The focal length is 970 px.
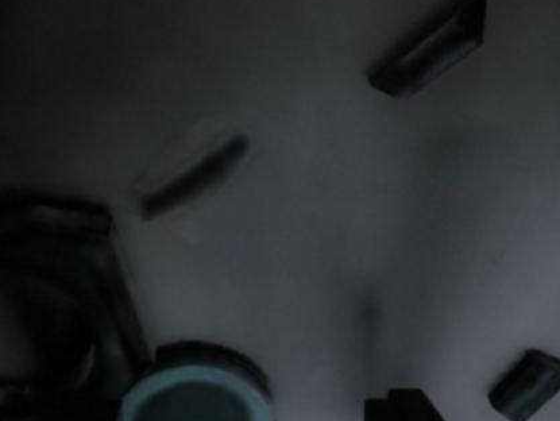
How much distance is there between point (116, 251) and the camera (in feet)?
0.384

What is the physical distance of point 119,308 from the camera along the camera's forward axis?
0.120 metres

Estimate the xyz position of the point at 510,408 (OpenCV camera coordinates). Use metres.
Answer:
(0.032, 0.027, 0.136)

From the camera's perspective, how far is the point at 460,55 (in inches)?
4.34

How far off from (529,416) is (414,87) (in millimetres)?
54

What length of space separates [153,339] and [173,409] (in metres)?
0.011

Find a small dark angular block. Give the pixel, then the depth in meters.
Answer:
(520, 396), 0.135 meters

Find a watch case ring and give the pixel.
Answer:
(33, 239)

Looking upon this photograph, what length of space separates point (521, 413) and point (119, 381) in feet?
0.184

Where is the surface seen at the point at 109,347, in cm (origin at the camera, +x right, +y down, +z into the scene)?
(-2.1, 1.7, 12.2)

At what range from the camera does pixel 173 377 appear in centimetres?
12.9

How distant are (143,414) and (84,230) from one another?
0.102ft

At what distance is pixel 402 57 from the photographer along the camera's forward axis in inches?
4.33

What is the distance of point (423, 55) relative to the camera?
11.0 centimetres

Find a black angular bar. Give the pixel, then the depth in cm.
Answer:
(464,30), 10.8 cm

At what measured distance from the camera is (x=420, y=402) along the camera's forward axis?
0.115 m

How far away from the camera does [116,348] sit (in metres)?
0.122
